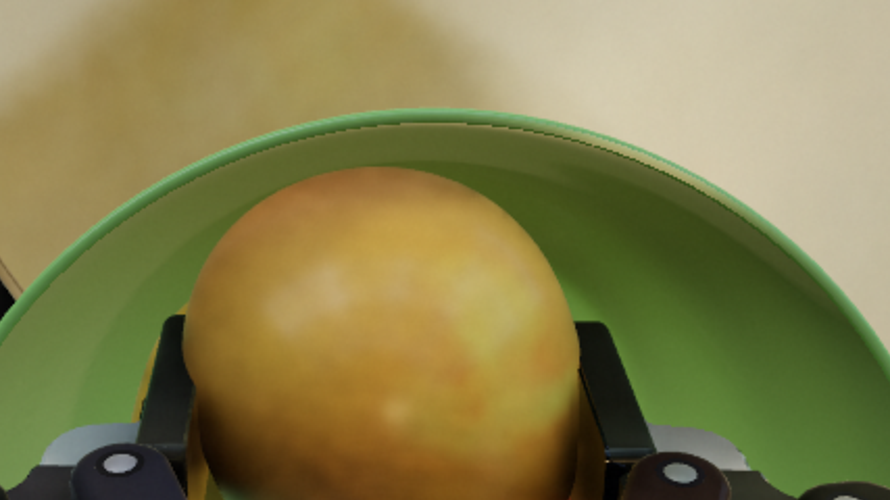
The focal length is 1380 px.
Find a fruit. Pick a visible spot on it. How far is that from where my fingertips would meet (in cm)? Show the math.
Where the fingertips would meet: pixel (383, 354), depth ≈ 21.4 cm
Fruit: pixel (451, 421), depth ≈ 17.1 cm
Ahead = object depth - fingertip depth = 17.1 - 21.4 = -4.3 cm
Right of the fingertips ≈ 0.7 cm
Down from the fingertips ≈ 0.1 cm
Straight-line distance = sqrt(ahead^2 + right^2 + down^2) = sqrt((-4.3)^2 + 0.7^2 + 0.1^2) = 4.4 cm
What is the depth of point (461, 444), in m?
0.17
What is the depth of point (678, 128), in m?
0.28
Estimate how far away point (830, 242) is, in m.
0.28
